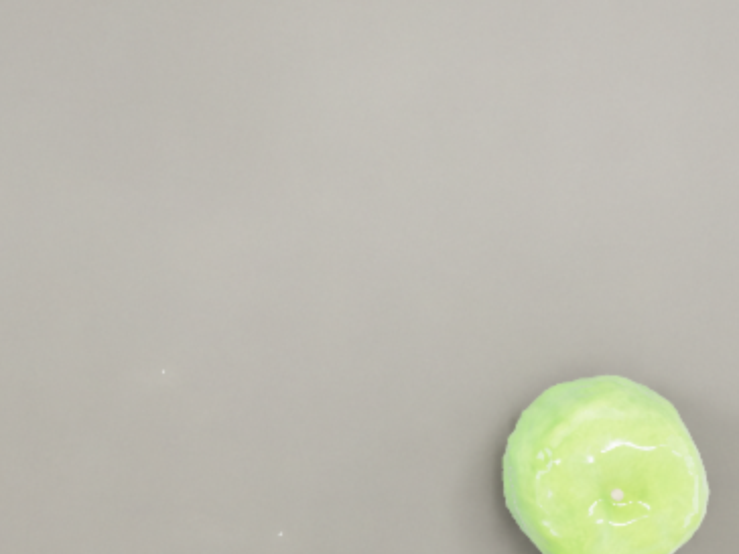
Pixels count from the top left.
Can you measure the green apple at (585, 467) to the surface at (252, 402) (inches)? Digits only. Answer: 5.8
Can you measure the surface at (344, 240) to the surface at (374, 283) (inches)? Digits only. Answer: 0.9
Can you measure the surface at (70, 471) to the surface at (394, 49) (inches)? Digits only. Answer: 8.9
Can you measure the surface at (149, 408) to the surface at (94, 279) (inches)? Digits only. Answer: 2.4
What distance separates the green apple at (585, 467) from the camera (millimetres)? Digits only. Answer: 305
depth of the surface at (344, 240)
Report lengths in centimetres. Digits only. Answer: 38.4
